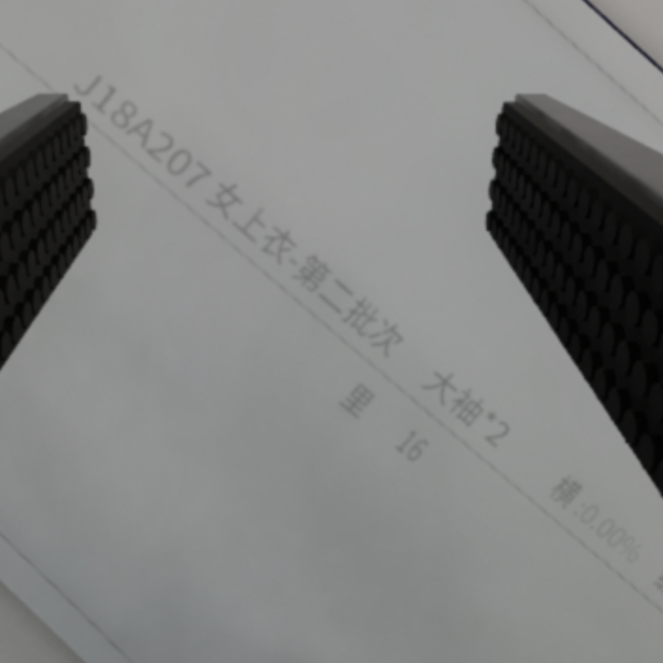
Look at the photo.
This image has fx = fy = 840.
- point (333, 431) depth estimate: 24.2 centimetres
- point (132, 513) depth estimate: 24.0 centimetres
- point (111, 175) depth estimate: 22.3 centimetres
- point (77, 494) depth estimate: 23.7 centimetres
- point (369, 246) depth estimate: 23.4 centimetres
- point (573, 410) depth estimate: 24.9 centimetres
